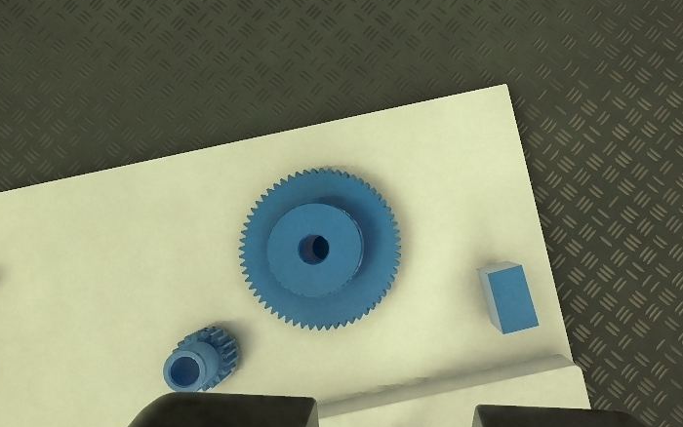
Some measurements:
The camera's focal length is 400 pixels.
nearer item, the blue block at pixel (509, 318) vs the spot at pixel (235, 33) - the blue block at pixel (509, 318)
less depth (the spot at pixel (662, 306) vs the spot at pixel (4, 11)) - the spot at pixel (662, 306)
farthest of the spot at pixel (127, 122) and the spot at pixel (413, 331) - the spot at pixel (127, 122)
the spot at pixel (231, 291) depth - 17 centimeters
